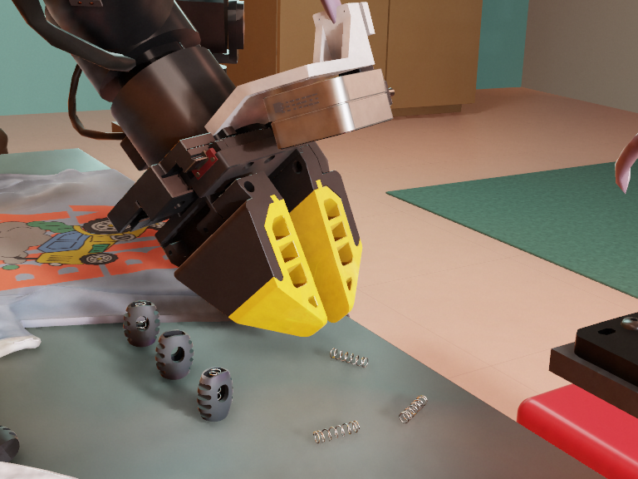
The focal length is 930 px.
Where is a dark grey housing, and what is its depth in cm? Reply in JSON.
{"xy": [206, 390], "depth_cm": 37.0}
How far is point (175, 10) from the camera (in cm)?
44.7
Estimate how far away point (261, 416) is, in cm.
38.6
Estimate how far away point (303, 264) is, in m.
0.426
